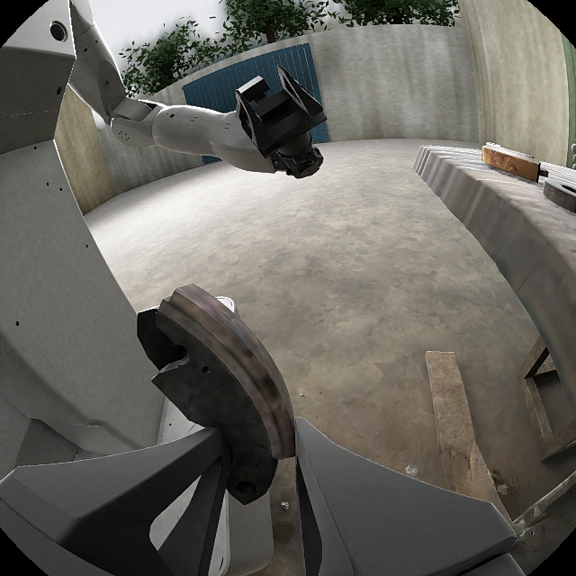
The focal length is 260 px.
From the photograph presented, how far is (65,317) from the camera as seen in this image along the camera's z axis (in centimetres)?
18.8

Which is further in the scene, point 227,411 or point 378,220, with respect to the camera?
point 378,220

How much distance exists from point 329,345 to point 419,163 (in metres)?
0.501

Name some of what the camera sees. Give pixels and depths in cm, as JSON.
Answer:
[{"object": "dark ring-shaped disc", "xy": [554, 187], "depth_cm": 9.3}]

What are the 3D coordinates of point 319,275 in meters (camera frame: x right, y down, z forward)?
(0.112, -0.044, 0.926)

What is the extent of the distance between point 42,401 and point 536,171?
487 millimetres

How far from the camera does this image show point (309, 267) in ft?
3.218

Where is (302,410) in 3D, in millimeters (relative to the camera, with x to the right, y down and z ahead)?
(33, 272, 528)

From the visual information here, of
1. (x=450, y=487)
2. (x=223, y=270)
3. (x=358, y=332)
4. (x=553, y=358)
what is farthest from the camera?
(x=223, y=270)

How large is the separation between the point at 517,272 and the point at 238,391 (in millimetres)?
144

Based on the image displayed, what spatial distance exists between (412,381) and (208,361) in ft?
1.905

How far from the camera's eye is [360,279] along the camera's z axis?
86.1 centimetres

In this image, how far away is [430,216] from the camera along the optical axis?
3.786 ft

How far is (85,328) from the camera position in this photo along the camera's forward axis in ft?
0.708

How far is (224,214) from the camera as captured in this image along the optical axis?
69.17 inches

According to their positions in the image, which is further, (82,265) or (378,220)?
(378,220)

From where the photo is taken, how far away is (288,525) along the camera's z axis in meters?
0.328

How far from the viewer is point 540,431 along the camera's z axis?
0.288 metres
